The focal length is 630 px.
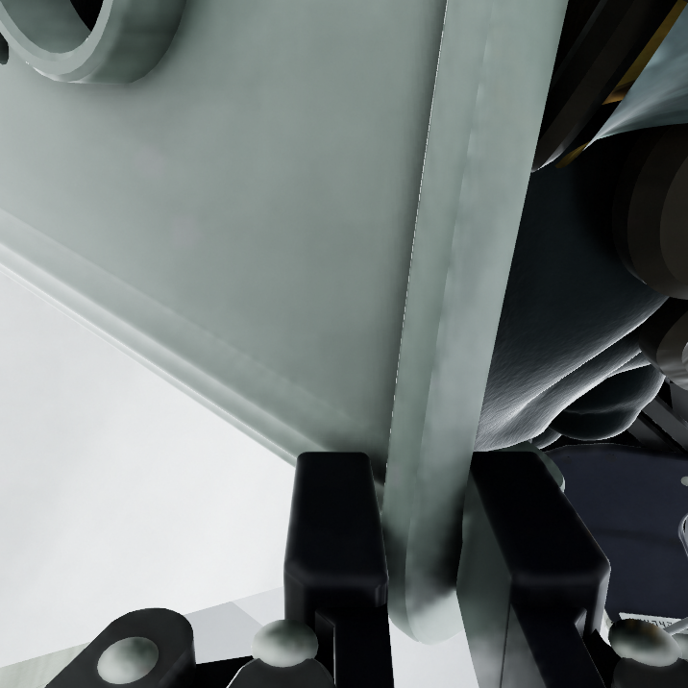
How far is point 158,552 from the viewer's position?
347 mm

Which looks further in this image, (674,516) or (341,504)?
(674,516)

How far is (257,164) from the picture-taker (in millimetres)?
60

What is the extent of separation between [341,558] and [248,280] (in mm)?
31

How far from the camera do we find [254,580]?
1.469 feet

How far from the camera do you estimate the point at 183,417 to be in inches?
12.78

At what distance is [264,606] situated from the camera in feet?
5.230

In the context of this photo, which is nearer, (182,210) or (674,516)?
(182,210)

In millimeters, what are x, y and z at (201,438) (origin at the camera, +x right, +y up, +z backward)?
(-78, -51, -343)

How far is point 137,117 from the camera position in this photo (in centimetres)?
6.9

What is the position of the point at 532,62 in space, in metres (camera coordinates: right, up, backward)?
(0.012, 0.017, -0.039)

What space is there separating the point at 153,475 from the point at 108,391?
64 millimetres

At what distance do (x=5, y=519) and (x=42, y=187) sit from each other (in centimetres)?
21.6

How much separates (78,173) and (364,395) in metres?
0.049

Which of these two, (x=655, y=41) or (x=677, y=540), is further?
(x=677, y=540)

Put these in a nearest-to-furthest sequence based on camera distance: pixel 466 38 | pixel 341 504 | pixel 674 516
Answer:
pixel 466 38 → pixel 341 504 → pixel 674 516

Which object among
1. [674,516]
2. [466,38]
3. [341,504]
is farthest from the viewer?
[674,516]

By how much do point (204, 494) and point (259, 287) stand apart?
31.9 cm

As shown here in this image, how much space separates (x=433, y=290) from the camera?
0.137ft

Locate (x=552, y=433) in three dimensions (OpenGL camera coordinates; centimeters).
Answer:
(5.4, -2.3, -16.5)

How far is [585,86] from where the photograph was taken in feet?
0.141

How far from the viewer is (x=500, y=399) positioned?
0.078 m

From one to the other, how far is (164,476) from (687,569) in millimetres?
239
